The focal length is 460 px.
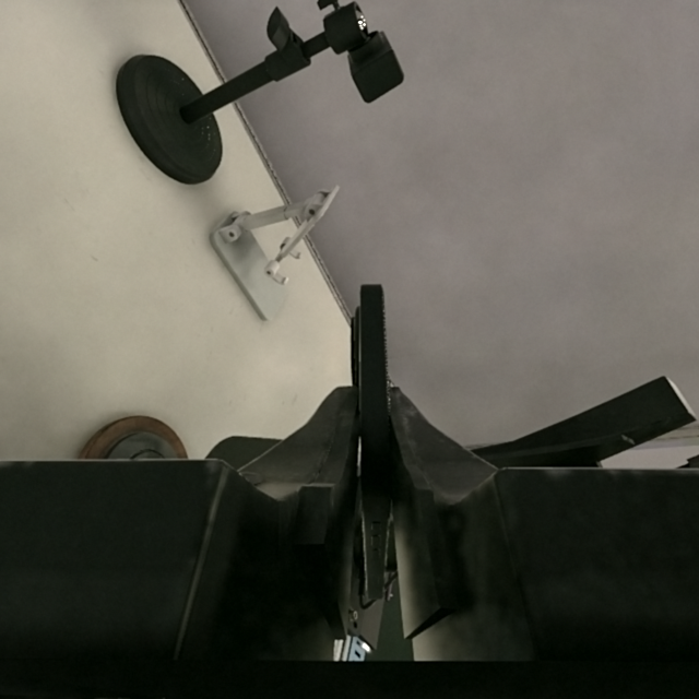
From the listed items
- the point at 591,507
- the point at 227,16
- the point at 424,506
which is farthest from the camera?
the point at 227,16

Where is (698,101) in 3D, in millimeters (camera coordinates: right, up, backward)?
(362, 257, -475)

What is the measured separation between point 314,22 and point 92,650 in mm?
603

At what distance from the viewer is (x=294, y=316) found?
1.894ft

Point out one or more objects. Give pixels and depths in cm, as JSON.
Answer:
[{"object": "black phone stand", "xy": [179, 104], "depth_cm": 42.3}]

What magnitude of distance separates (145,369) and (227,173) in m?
0.26

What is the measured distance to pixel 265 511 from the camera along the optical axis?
0.05m

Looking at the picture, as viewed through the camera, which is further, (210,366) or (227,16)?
(227,16)

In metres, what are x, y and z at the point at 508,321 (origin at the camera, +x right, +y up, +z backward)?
(0.244, 0.043, -0.703)

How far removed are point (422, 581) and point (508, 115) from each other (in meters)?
0.57

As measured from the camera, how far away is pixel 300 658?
67 mm

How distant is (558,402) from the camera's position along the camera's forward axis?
2.608 ft

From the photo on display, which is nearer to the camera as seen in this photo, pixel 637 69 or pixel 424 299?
pixel 637 69

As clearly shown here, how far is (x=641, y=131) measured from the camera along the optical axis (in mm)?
503

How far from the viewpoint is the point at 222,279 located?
0.47 meters

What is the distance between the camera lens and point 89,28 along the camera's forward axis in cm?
37.4

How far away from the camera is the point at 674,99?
478 mm

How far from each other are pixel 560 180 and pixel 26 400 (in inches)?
22.78
